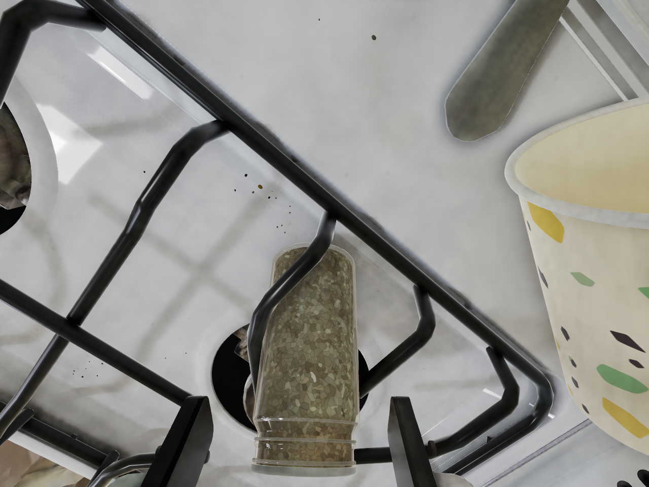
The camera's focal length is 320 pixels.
> Measure the straight-line distance from the black stove grate near column 13, row 38 to the silver spoon near column 495, row 79. I need it in meters.
0.156 metres.
> Which has the lower depth value, the silver spoon near column 495, row 79 or pixel column 264, row 210?
The silver spoon near column 495, row 79.
> Tell me the distance from the camera to the black stove grate near column 13, row 38. I need it in meters.
0.095 metres.
> Could you estimate how far pixel column 421, row 36 is from the camera? I need it in meters.
0.116 metres.
> Work out whether pixel column 167, row 313 or pixel column 138, row 212 is the more distant one.
Pixel column 167, row 313.
> how far apart pixel column 138, row 212 and pixel column 421, row 36
I need it in meters.
0.121 metres.
